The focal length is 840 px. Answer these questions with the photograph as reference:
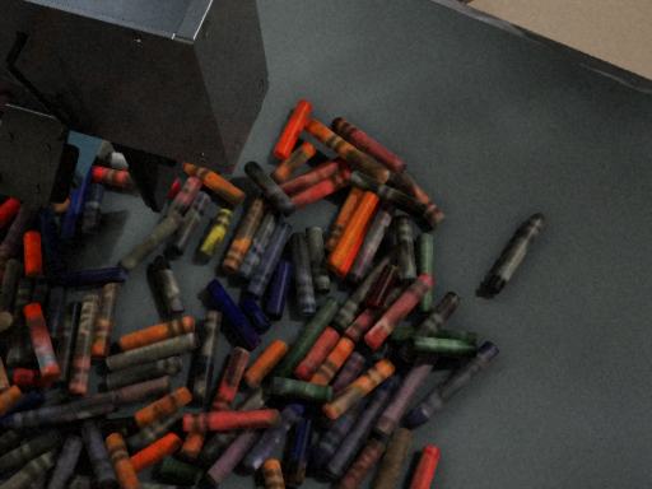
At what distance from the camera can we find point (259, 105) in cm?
32.8

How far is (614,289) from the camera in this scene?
41.7 centimetres

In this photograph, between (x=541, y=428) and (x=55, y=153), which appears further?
(x=541, y=428)

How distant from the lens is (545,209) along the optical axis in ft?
1.43

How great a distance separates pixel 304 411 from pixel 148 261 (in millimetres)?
113

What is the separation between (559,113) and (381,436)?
0.20 metres

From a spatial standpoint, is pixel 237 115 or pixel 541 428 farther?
pixel 541 428

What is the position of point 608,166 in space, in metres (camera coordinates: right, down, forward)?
(0.150, -0.042, 0.445)

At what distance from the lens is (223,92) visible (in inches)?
11.11

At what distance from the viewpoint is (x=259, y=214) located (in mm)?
433

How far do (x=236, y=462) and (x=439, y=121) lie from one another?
0.21 m

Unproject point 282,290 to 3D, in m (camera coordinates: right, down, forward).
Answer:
(-0.022, 0.023, 0.415)

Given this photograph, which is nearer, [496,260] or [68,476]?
[68,476]

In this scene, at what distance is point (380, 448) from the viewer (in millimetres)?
383

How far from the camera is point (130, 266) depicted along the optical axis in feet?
1.39

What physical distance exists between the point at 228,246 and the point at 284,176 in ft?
0.15

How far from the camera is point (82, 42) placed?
0.26 metres
